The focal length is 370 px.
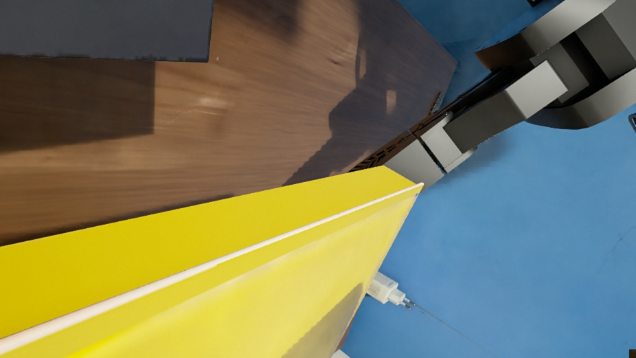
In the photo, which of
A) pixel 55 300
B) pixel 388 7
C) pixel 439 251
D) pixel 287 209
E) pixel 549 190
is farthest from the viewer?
pixel 439 251

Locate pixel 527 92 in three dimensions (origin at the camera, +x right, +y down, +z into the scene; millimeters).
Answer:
(98, -41, 179)

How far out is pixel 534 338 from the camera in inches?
20.65

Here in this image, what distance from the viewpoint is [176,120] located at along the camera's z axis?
197 millimetres

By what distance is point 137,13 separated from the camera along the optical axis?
7.7 cm

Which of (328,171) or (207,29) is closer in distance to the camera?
(207,29)

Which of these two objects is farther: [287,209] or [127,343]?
[287,209]

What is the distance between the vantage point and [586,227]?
0.491 m

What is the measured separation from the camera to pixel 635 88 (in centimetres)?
16.7

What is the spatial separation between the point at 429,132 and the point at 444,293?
0.456 meters

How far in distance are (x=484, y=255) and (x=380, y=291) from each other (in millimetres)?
159

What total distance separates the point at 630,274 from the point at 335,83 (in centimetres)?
43.7

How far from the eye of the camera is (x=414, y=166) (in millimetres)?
199

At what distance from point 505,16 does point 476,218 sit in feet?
0.941

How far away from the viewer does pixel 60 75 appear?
0.469 ft

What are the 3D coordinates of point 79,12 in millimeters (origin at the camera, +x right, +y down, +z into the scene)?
(-47, -33, 68)

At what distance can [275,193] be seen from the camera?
7.5 cm
